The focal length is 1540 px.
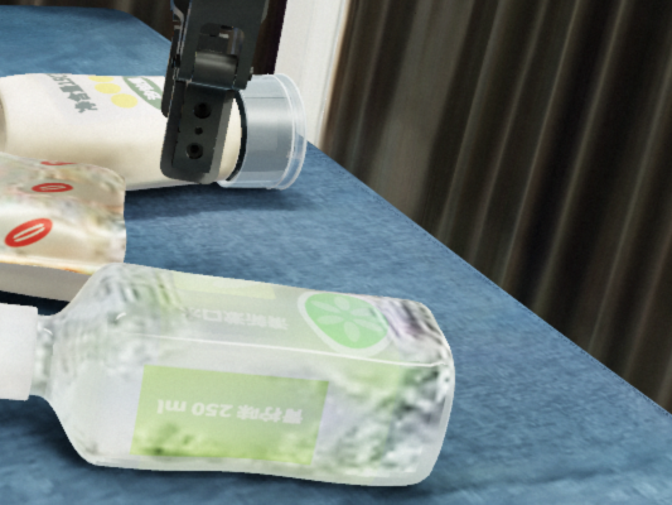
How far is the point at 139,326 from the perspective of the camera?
19.04 inches

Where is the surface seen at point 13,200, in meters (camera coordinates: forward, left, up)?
(0.575, 0.120, 0.020)

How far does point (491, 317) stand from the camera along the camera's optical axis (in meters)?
0.67

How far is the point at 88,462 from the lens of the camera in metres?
0.50

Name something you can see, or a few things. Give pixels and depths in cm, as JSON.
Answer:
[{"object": "clear bottle", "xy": [304, 360], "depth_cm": 49.6}]

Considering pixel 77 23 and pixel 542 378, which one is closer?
pixel 542 378

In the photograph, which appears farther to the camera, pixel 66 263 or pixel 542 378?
pixel 542 378

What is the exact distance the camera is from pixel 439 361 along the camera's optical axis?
19.99 inches

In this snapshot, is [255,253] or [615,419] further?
[255,253]

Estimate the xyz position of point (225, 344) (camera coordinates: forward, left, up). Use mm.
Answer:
(489, 35, -29)

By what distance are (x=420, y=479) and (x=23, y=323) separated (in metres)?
0.14

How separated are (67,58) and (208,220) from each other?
214 mm

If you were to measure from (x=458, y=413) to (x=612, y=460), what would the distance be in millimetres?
60

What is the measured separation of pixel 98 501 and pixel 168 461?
0.03 metres

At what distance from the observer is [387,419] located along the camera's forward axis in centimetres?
50.6

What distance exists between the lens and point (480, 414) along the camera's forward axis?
0.59m

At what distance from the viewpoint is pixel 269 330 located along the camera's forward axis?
49.6cm

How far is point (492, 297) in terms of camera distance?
2.273 ft
